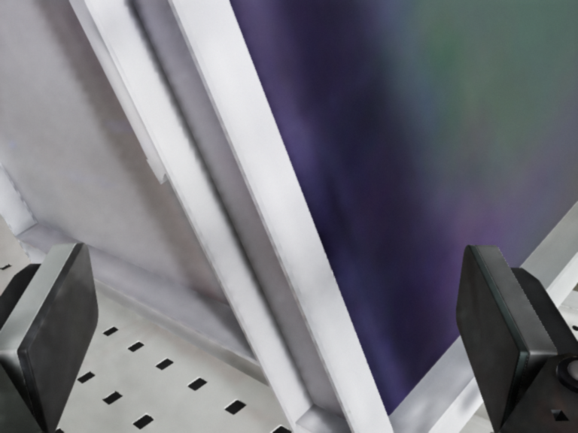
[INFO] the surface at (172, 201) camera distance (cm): 25
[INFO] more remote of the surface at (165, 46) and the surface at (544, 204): surface at (544, 204)
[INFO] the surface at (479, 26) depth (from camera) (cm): 24
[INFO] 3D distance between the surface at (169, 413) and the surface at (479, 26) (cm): 26
